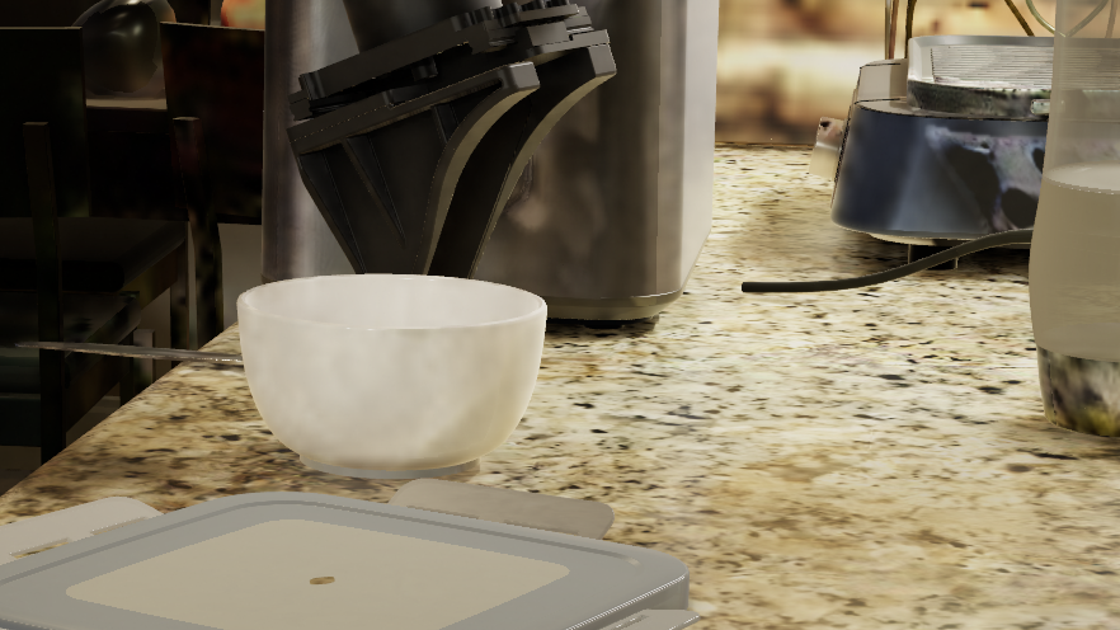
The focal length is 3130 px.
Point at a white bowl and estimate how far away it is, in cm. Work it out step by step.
Pixel: (354, 343)
Endpoints: (246, 376), (537, 376)
Apparent size = 537 - 246 = 291 px
True size: about 10.0 cm
Distance from the camera = focal length * true size / apparent size = 3130 * 10.0 / 291 = 107.6 cm
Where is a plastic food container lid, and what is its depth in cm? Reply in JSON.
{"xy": [400, 597], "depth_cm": 88.8}
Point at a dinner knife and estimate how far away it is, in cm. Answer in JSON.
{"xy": [227, 360], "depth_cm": 125.6}
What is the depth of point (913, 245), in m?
1.53
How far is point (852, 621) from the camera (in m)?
0.91
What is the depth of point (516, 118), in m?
1.20
